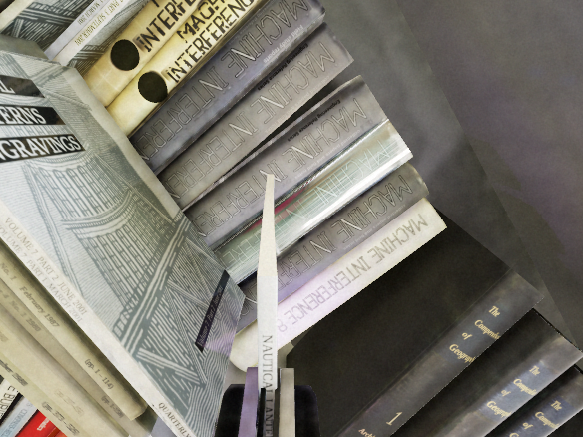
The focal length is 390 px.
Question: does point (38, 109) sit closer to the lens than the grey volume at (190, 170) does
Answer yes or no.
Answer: Yes

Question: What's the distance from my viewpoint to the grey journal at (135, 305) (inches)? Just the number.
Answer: 8.4

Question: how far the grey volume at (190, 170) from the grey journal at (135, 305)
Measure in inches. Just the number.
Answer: 6.3

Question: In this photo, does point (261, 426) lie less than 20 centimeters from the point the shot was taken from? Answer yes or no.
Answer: Yes

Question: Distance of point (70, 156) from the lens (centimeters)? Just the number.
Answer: 23.8

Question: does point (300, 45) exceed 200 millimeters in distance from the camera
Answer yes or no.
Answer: Yes

